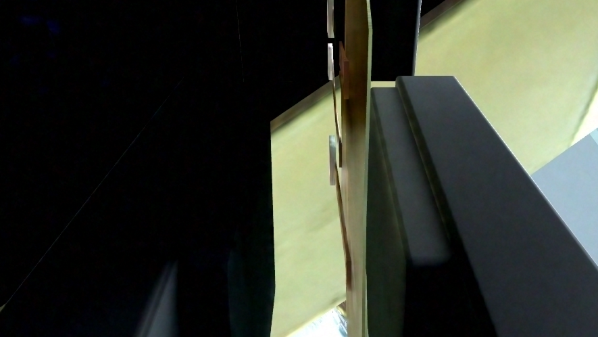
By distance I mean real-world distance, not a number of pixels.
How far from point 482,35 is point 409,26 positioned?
156 millimetres

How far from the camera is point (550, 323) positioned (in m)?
0.03

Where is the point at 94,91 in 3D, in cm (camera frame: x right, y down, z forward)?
(-14.9, -5.6, 49.8)

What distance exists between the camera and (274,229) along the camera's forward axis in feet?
0.89

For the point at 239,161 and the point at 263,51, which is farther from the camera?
the point at 263,51

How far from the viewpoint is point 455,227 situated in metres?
0.04

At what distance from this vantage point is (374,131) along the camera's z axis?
66mm

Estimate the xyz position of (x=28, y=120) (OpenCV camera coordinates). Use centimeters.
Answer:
(-16.8, -3.0, 42.5)

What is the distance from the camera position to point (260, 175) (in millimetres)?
64

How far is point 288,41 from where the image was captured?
0.08 meters

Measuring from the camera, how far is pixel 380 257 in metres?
0.06

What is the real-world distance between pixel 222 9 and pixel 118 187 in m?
0.67

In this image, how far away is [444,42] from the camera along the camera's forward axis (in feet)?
0.71

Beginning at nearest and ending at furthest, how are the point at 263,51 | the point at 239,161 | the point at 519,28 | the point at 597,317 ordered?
the point at 597,317
the point at 239,161
the point at 263,51
the point at 519,28

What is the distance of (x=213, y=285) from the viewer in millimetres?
42

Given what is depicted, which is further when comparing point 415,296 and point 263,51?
point 263,51

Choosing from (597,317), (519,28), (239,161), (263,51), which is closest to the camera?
(597,317)

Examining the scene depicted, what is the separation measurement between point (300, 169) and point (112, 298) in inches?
8.02

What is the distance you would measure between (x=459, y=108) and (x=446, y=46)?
163mm

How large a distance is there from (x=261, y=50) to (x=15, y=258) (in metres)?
0.33

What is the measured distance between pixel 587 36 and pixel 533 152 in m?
0.09

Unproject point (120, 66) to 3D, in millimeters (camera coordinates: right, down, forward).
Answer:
(-137, -78, 519)

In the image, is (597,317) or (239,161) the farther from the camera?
(239,161)
